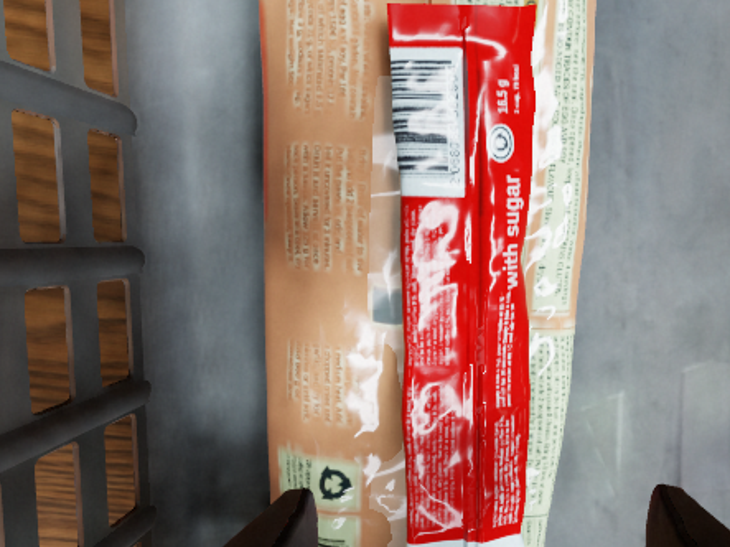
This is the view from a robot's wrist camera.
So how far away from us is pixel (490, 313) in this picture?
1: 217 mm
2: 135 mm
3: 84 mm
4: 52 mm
2: 135 mm
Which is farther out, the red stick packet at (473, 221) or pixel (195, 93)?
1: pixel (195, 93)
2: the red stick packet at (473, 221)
1: pixel (195, 93)
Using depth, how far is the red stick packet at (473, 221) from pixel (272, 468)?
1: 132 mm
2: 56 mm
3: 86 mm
3: 86 mm
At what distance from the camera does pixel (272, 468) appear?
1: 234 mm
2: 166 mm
2: 166 mm
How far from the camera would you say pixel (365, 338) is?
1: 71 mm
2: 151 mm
2: 151 mm
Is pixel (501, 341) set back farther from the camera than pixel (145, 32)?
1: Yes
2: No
2: No
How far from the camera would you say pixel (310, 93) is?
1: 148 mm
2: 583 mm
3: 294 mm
1: 148 mm
